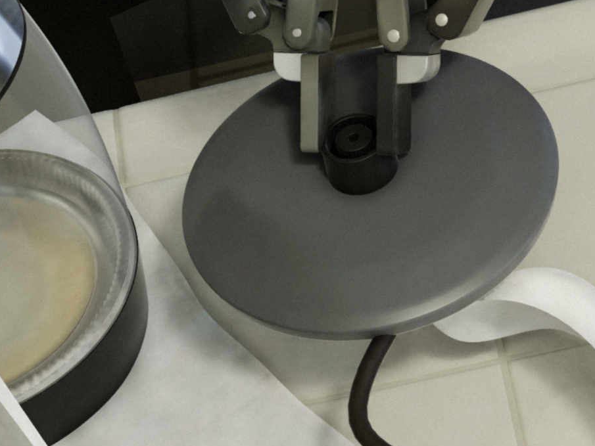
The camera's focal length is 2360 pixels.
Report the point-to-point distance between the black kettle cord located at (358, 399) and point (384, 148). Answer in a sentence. Going straight from the black kettle cord located at (358, 399) to point (384, 148) covers 96 millimetres.
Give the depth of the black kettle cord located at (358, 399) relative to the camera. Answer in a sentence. Along the camera's viewing axis, the black kettle cord located at (358, 399) is 843 millimetres out.
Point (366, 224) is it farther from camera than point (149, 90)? no
